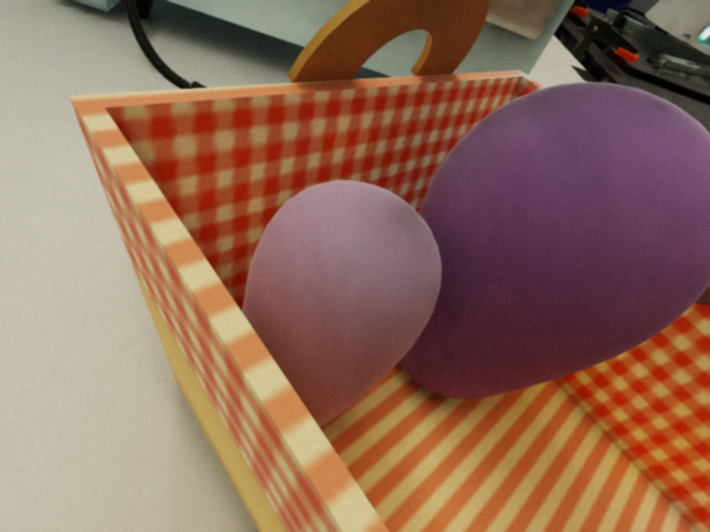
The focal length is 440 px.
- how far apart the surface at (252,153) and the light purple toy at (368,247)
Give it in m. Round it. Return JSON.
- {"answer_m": 0.06}
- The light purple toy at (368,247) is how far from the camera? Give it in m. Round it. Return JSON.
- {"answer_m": 0.08}
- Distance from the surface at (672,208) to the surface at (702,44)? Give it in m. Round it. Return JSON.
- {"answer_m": 0.90}
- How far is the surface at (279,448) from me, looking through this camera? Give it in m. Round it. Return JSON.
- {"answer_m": 0.06}
